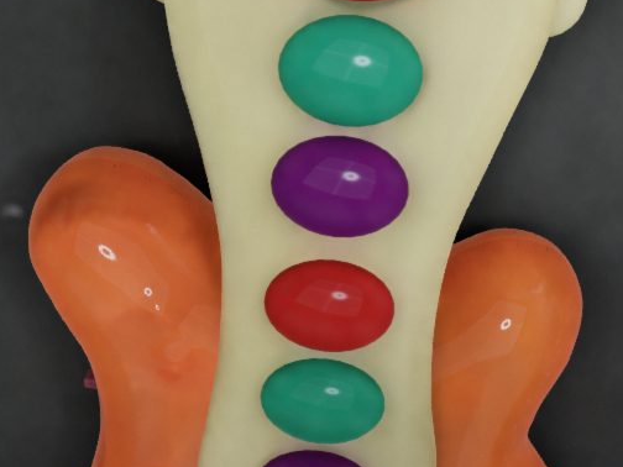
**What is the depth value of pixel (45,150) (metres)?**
0.16 metres

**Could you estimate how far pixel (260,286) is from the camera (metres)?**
0.14 metres

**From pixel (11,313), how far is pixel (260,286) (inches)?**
2 inches

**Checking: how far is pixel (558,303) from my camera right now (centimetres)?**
15 centimetres

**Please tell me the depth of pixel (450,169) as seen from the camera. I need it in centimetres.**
13 centimetres

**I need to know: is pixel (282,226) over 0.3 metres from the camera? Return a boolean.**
false

